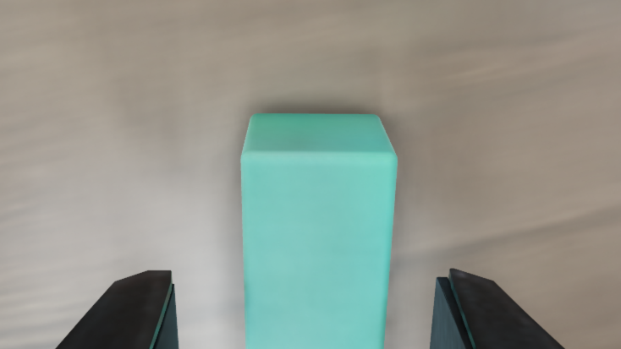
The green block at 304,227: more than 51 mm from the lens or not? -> Yes
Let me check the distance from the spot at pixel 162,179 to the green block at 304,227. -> approx 45 mm
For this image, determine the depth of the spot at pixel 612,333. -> That's 170 mm.
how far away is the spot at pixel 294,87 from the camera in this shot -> 143 mm or so.
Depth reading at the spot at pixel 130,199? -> The camera is 152 mm from the spot at pixel 130,199.
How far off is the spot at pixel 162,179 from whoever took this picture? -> Roughly 151 mm from the viewpoint.
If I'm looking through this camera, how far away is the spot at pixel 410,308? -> 165 mm.
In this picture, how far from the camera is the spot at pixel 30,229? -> 155 mm from the camera.
